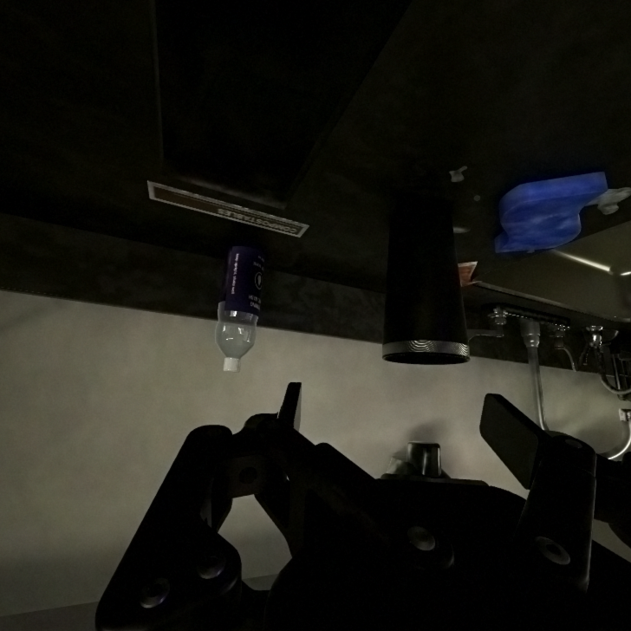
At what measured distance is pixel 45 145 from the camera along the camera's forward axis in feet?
0.925

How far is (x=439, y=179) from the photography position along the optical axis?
0.975 feet

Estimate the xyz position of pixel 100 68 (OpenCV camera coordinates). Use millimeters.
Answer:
(-147, -169, 208)

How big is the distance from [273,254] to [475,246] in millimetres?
288

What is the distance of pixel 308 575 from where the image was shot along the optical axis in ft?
0.202

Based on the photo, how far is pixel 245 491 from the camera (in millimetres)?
103

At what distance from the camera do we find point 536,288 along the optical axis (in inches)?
25.08

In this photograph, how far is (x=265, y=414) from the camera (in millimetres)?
124

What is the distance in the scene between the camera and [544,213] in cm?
30.6

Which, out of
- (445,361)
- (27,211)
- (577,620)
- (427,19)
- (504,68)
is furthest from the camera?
(27,211)

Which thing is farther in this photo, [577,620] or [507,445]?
[507,445]

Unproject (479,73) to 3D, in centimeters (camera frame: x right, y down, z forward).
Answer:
(10.6, -15.6, 19.8)

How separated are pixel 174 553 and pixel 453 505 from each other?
0.213 ft

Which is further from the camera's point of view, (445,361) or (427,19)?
(445,361)

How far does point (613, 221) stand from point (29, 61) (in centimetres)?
54.7

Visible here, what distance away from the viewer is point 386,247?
0.438 meters

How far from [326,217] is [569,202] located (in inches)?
9.32

